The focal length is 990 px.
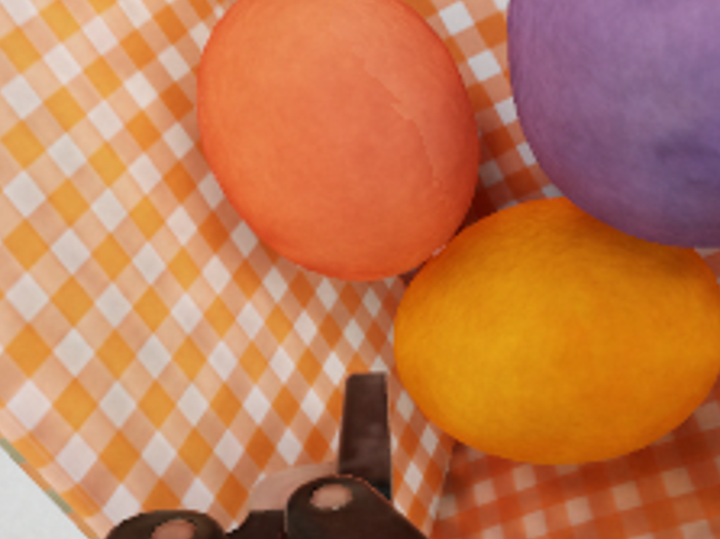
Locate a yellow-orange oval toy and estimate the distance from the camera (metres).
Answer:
(582, 343), 0.157 metres

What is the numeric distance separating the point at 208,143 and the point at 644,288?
0.245 ft

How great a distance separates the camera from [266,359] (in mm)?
177

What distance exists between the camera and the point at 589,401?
0.159m

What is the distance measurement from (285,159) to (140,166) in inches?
1.09

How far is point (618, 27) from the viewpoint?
0.117 m

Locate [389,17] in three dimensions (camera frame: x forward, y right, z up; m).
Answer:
(0.152, 0.005, 0.038)

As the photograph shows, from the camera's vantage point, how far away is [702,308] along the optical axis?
0.532 ft

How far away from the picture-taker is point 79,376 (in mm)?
145

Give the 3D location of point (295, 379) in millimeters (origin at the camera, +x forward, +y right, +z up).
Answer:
(182, -12, -20)

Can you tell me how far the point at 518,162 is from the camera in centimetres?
19.8

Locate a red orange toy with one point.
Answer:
(385, 140)

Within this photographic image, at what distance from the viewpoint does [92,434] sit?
0.144m

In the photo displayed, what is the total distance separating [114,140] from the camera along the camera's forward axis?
0.526 ft
